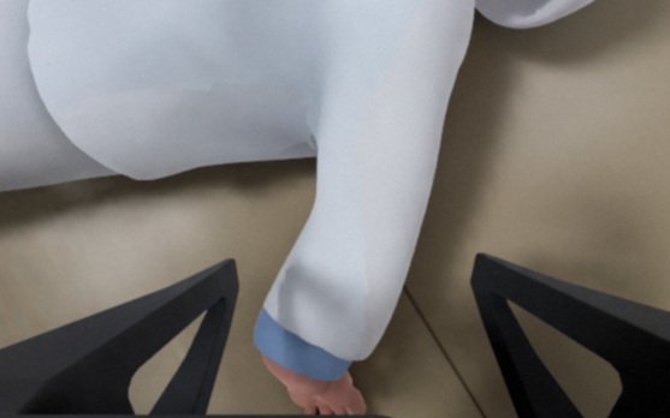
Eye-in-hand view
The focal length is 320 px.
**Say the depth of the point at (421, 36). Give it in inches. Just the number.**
4.3

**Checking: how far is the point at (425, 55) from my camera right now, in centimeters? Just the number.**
11.0

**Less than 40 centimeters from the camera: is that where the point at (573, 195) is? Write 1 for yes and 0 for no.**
1

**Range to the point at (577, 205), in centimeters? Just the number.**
19.1

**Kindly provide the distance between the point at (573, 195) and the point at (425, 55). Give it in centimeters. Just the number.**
14.4

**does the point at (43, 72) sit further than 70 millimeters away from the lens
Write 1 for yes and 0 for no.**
1

